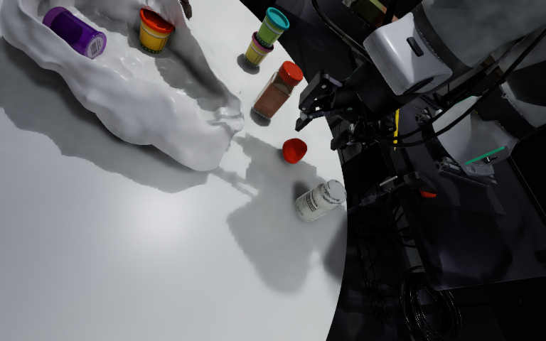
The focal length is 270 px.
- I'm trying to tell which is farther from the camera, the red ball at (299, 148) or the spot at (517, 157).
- The spot at (517, 157).
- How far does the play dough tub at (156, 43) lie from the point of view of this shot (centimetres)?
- ~43.8 cm.
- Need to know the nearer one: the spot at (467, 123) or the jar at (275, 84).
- The jar at (275, 84).
